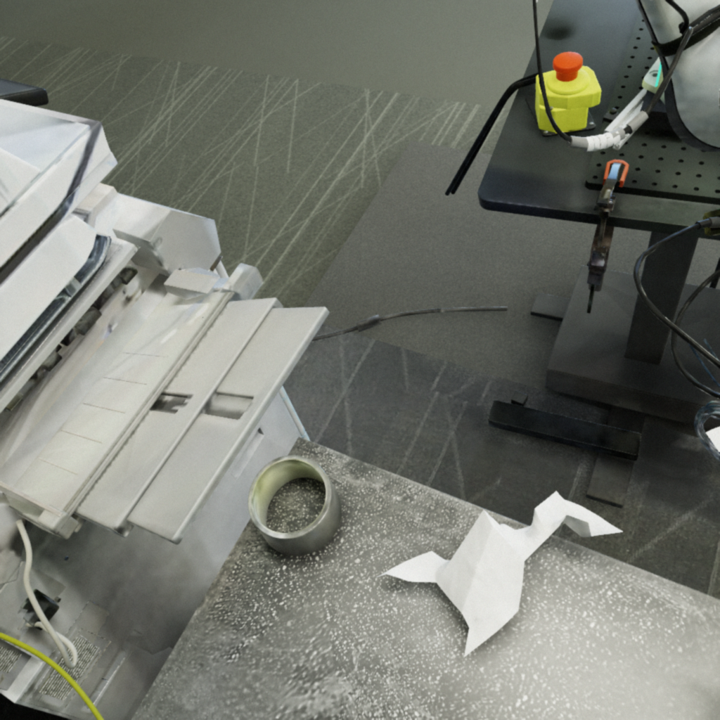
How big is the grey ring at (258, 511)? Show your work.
True span ≈ 9.7 cm
Opposite edges: (266, 464), (322, 547)
Apparent span = √((322 - 266)² + (547 - 464)²) = 100 px
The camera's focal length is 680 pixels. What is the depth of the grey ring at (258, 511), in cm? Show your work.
Distance from the camera = focal length · true span / apparent span = 680 · 9.7 / 100 = 66.0 cm
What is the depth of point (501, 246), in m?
1.99
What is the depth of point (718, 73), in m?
0.55
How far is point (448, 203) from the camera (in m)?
2.13
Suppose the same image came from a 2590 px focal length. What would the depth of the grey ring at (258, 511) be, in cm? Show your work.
Distance from the camera = focal length · true span / apparent span = 2590 · 9.7 / 100 = 251.2 cm
